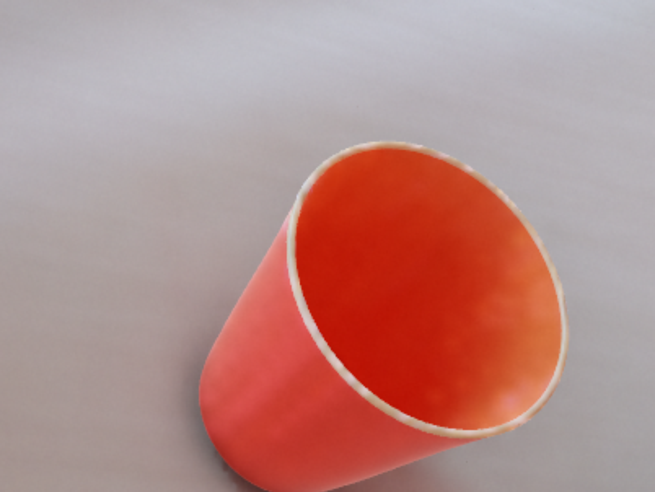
[request] How far into the scene is the orange-red plastic cup at 440,282, counting from the camera? [cm]
[reply] Approximately 32.7cm.
[request] Depth estimate for point 527,344, please. [cm]
[reply] Its depth is about 30.3cm.
[request] what is distance between point 383,375 and the orange-red plastic cup at 440,282
[cm]
[reply] Close to 3.8cm.
[request] What distance is point 476,329 from the camera at? [cm]
[reply] Looks like 32.0cm.
